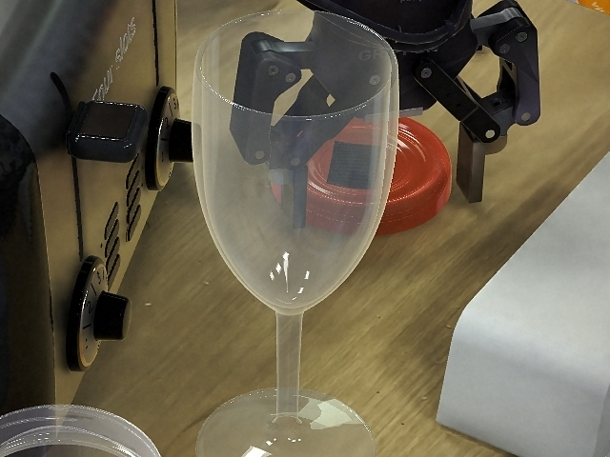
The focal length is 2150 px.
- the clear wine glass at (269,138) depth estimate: 80.4 centimeters.
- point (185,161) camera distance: 105.5 centimeters.
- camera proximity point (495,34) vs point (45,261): Point (45,261).
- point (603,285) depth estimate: 96.1 centimeters.
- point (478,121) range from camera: 105.8 centimeters.
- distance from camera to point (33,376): 89.8 centimeters.
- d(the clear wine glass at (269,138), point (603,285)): 22.3 centimeters.
